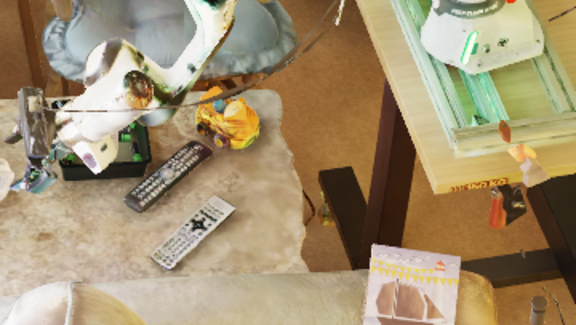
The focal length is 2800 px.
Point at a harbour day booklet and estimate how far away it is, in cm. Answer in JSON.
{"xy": [405, 282], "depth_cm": 479.4}
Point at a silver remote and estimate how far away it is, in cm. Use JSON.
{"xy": [204, 228], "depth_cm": 502.7}
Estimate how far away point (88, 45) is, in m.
5.49
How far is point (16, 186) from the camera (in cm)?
497.4
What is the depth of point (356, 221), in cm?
567.7
